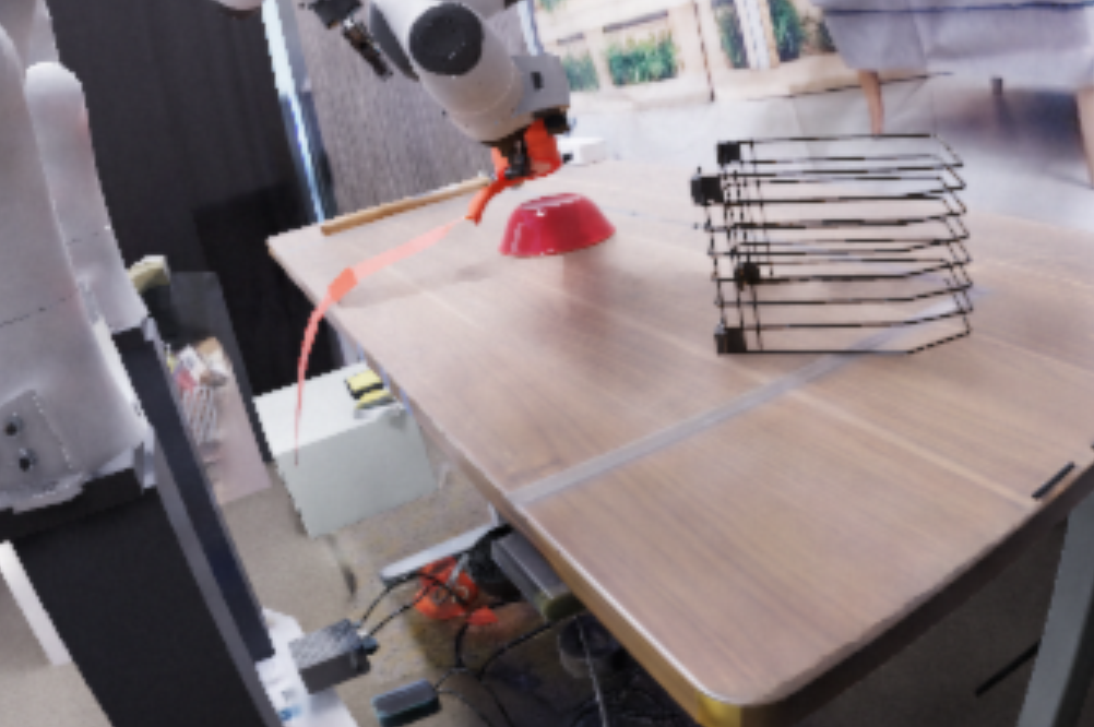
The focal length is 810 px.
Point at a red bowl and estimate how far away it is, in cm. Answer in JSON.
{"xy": [538, 221], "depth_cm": 102.8}
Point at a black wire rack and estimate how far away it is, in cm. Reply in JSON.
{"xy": [732, 345], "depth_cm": 61.6}
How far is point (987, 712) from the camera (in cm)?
111.5
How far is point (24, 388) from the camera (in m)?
0.558
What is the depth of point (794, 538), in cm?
39.6
